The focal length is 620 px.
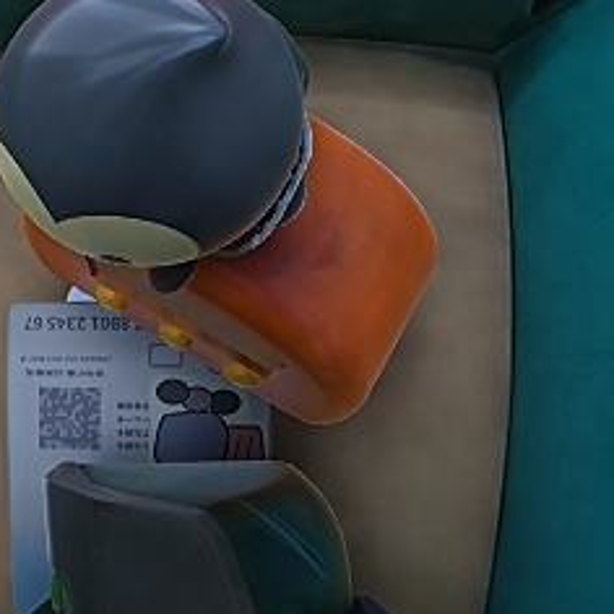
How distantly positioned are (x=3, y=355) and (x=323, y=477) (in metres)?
0.073

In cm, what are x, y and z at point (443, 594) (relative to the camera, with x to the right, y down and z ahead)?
(3.4, 6.5, 13.0)

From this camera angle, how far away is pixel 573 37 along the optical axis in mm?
115

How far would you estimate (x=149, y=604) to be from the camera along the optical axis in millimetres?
69

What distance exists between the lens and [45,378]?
0.117 metres

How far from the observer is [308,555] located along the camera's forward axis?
8.3cm

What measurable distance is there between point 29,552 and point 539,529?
108mm

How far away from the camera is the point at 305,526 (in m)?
0.086

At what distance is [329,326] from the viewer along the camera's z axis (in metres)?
0.082

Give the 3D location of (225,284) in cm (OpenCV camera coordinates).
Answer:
(-1.0, -0.3, 7.8)

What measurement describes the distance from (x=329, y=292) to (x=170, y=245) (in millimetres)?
31

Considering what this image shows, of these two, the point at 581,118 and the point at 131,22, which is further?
the point at 581,118

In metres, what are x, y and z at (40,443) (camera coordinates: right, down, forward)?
(-0.054, 0.027, 0.115)

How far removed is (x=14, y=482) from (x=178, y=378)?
0.041 metres

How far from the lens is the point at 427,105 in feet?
0.452

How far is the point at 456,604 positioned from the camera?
0.130 m

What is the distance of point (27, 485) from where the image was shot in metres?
0.114

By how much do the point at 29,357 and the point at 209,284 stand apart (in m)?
0.059

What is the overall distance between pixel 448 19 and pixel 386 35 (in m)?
0.016
